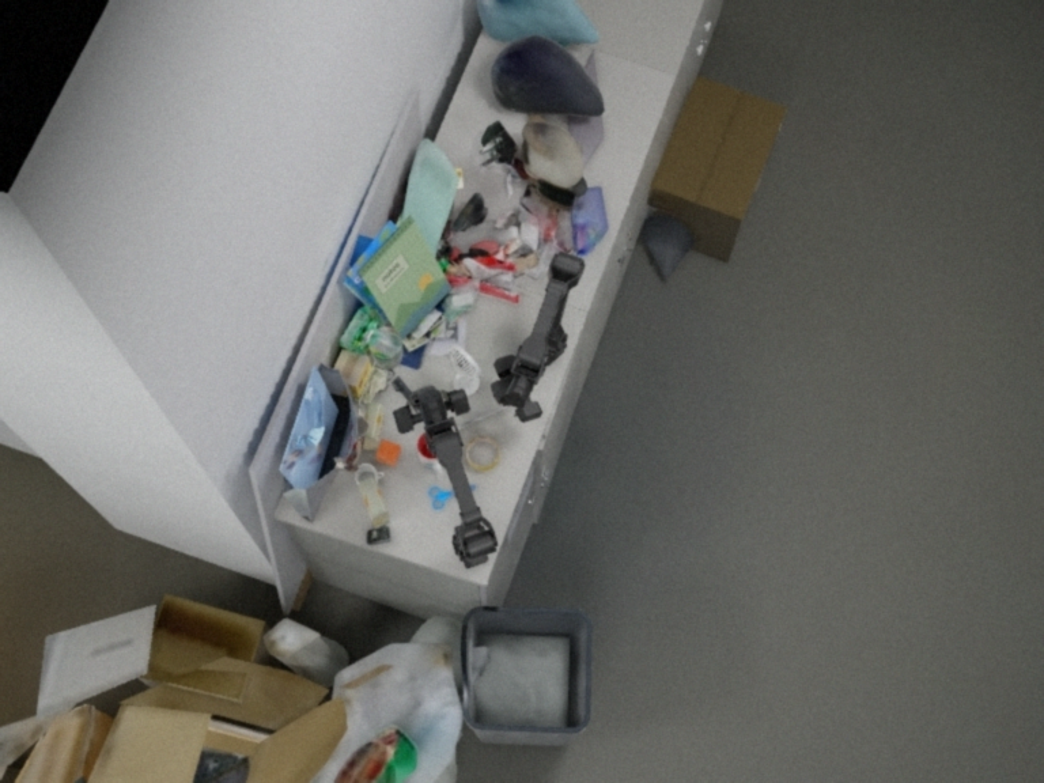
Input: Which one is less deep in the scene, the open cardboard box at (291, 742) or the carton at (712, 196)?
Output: It looks like the open cardboard box is nearer.
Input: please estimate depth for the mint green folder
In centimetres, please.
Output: 419 cm or so.
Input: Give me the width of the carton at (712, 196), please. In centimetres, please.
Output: That'd be about 33 cm.
